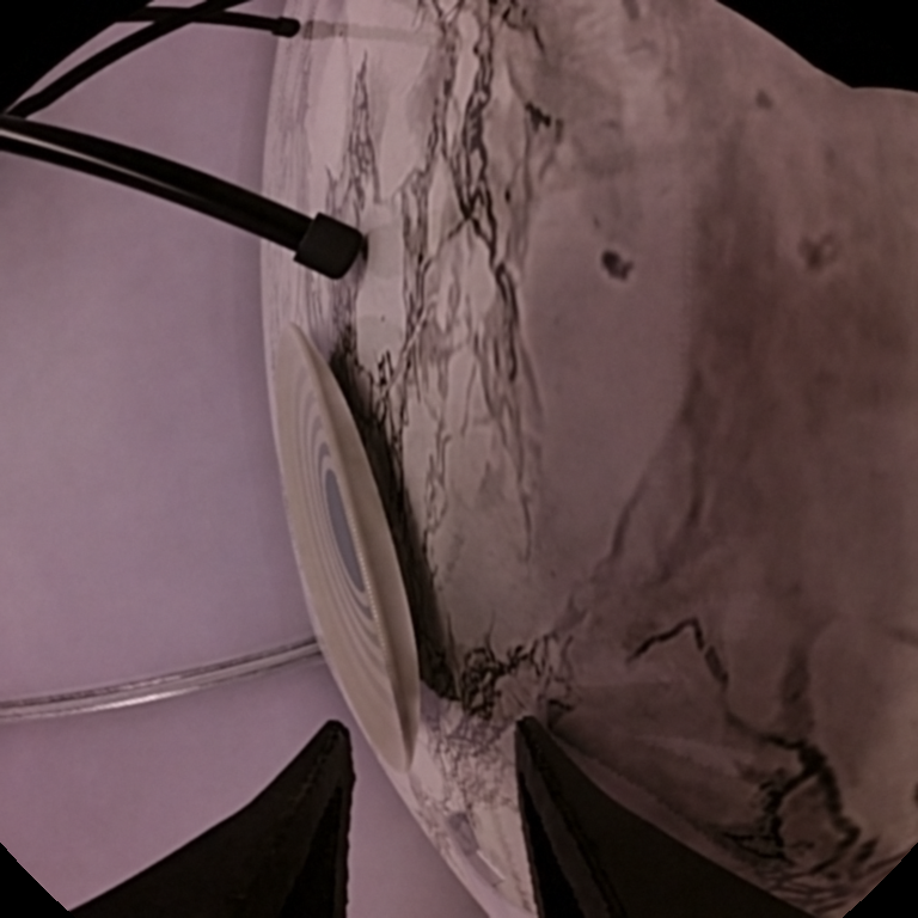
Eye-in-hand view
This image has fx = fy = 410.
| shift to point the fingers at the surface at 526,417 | 0.019 meters to the right / 0.074 meters up |
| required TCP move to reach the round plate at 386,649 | 0.011 meters to the left / 0.015 meters up / 0.018 meters forward |
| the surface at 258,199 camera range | 0.096 meters |
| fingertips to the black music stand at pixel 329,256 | 0.135 meters |
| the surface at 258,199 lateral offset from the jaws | 0.051 meters to the left |
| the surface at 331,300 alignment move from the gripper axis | 0.042 meters to the left / 0.109 meters up |
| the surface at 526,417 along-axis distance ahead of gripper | 0.009 meters |
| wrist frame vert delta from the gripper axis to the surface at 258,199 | 0.136 meters up |
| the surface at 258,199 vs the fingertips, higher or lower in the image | higher |
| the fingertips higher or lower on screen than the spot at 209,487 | lower |
